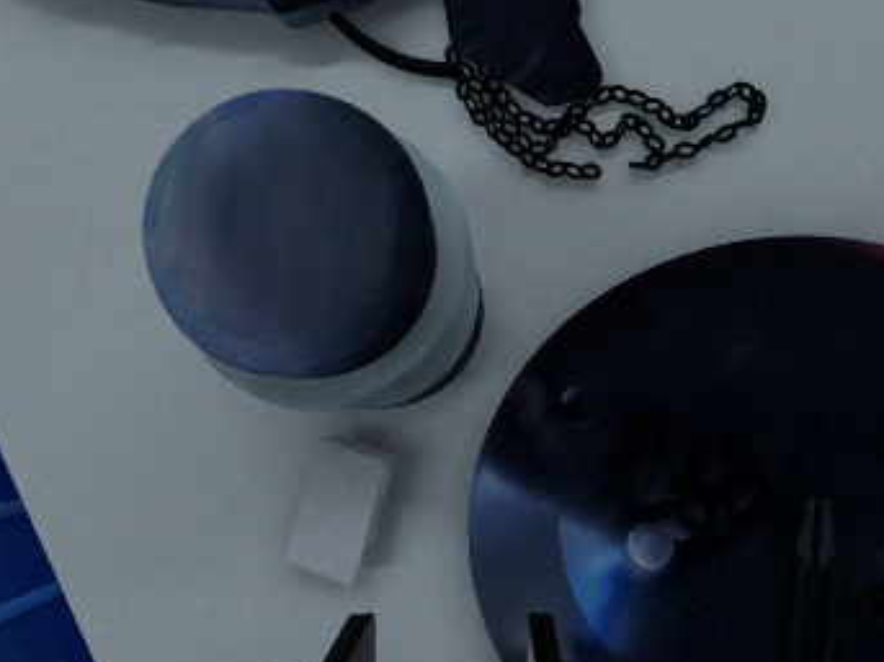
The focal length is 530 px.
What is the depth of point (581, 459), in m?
0.228
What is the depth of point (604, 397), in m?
0.228
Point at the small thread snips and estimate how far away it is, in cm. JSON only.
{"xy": [831, 578], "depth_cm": 21.8}
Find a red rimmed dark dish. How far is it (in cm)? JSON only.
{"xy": [733, 307], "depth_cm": 22.6}
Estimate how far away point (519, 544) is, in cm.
22.4
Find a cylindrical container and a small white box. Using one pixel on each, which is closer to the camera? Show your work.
Cylindrical container: at (295, 181), depth ≈ 11.5 cm
Small white box: at (349, 464), depth ≈ 21.3 cm
Comparison: 11.5 < 21.3
Closer: cylindrical container
